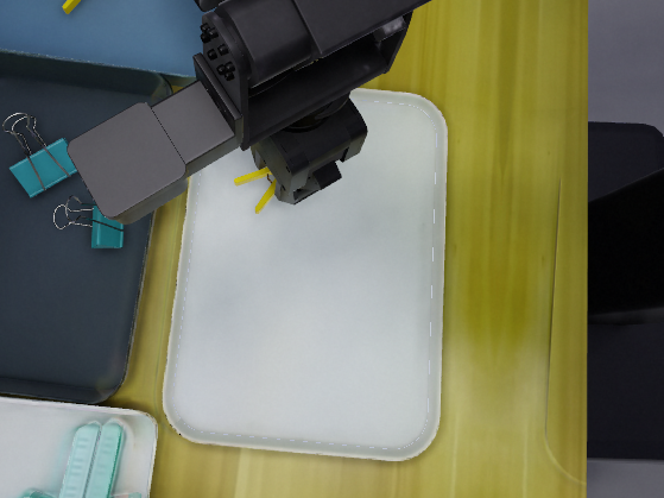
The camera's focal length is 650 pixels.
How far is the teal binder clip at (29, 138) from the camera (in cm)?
55.4
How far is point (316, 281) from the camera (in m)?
0.549
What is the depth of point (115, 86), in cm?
57.7
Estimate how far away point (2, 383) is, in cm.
50.4
